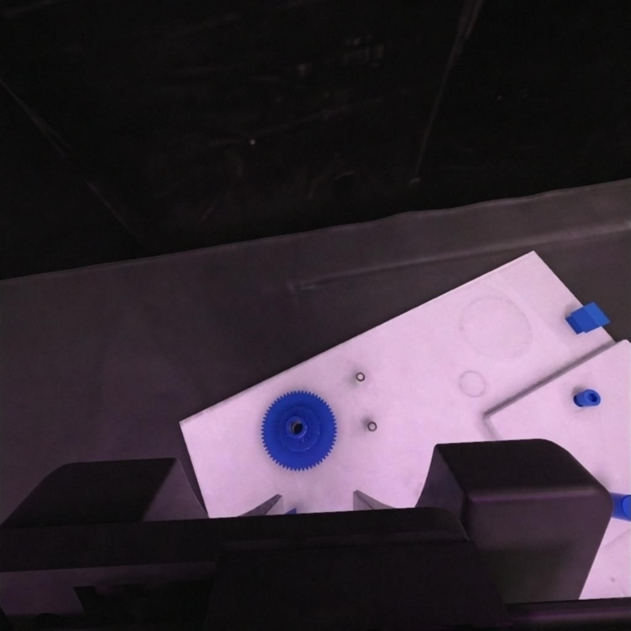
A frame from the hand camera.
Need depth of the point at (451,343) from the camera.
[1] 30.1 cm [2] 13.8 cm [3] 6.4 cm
[1]
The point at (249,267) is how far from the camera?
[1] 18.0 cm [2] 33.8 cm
[2]
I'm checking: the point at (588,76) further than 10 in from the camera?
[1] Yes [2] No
[1]
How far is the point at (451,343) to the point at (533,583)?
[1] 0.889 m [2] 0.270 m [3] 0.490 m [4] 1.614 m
[2]
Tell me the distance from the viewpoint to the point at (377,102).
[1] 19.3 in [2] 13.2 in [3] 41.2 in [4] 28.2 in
[4]
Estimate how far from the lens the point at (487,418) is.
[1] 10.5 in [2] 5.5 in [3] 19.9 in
[1]
